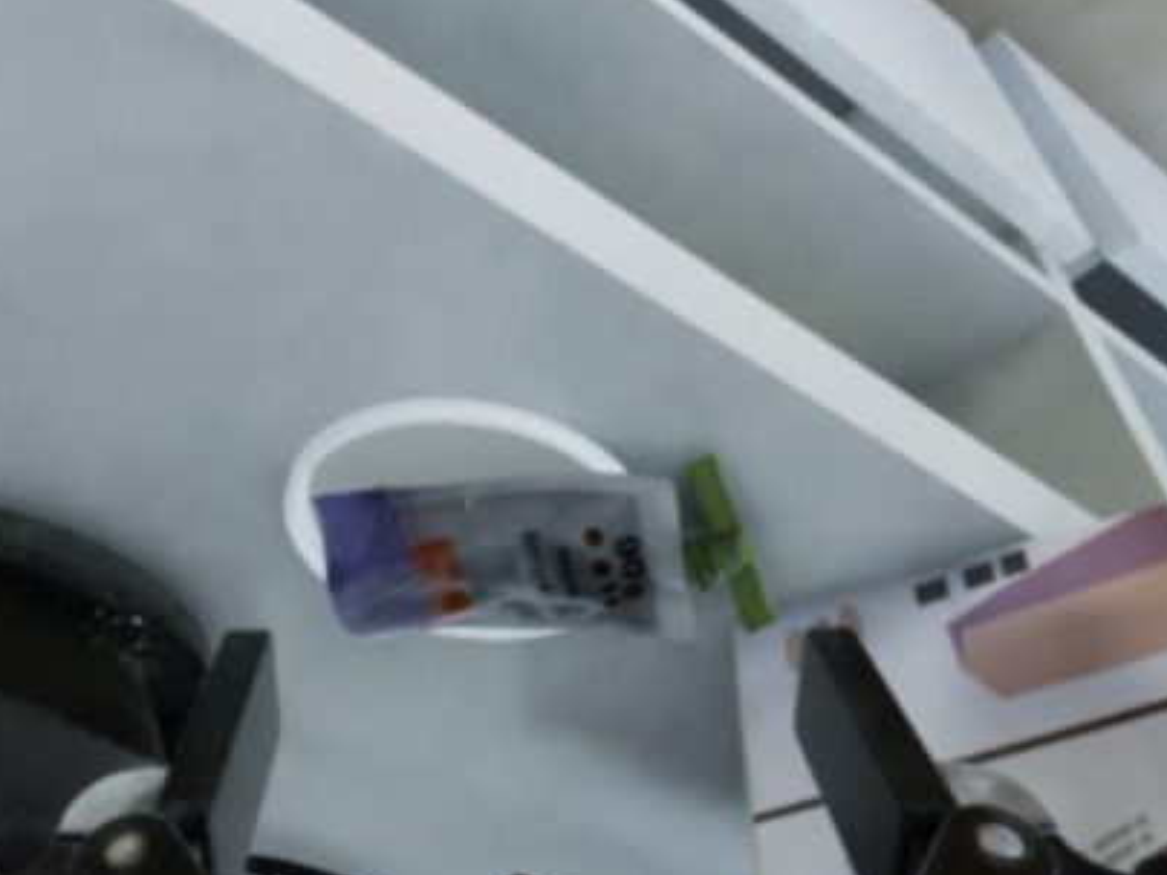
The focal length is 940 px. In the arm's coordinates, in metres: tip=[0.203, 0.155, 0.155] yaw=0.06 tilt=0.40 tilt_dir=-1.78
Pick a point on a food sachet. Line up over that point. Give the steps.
Food sachet: pixel (515, 579)
Where the gripper would land: (564, 280)
Offset right in the image ≈ -0.009 m
Offset up in the image ≈ -0.103 m
Image right, in the arm's axes = (cos(yaw), sin(yaw)) = (cos(0.06), sin(0.06)) = (0.998, 0.060)
Image up, in the arm's axes = (-sin(yaw), cos(yaw)) = (-0.060, 0.998)
Move = offset right * image right + offset up * image up = -0.009 * (0.998, 0.060) + (-0.103) * (-0.060, 0.998) = (-0.003, -0.103) m
New position = tip + move = (0.203, 0.155) + (-0.003, -0.103) = (0.200, 0.052) m
Length of the move = sqrt((-0.003)^2 + (-0.103)^2) = 0.103 m
Lined up before moving (within 0.02 m)? 0.103 >= 0.02, so no
